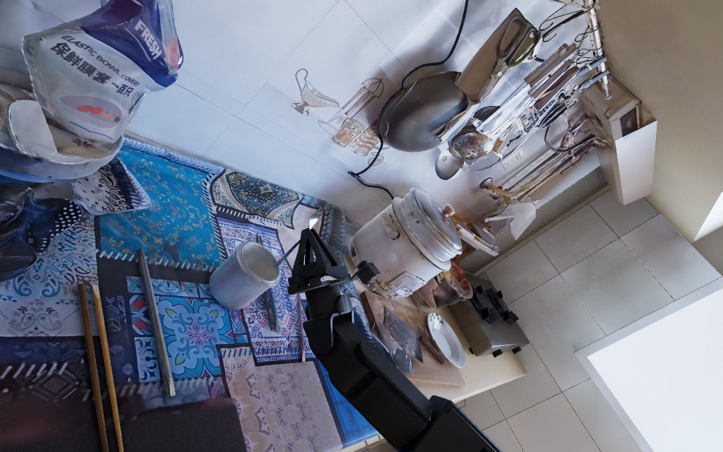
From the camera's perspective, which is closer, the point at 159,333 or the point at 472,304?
the point at 159,333

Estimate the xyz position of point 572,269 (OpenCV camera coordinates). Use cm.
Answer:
(100.9, 20.8, 189.2)

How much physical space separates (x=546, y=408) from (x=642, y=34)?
63.86 inches

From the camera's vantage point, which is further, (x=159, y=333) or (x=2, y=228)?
(x=159, y=333)

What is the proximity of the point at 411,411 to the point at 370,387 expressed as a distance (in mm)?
68

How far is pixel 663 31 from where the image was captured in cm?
75.2

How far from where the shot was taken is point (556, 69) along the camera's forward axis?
94.6 cm

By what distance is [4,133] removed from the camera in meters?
0.464

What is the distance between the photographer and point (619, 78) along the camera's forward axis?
42.84 inches

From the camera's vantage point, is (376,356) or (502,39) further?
(502,39)

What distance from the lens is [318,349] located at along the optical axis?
1.989 ft

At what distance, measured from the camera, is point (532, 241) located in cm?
202.0

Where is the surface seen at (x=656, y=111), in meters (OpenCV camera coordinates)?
(0.769, -0.299, 1.028)

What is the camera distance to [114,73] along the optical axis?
52.4 cm

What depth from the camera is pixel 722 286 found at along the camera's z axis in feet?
5.102

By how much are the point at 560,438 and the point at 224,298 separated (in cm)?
177.5

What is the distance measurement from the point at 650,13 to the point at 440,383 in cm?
97.2
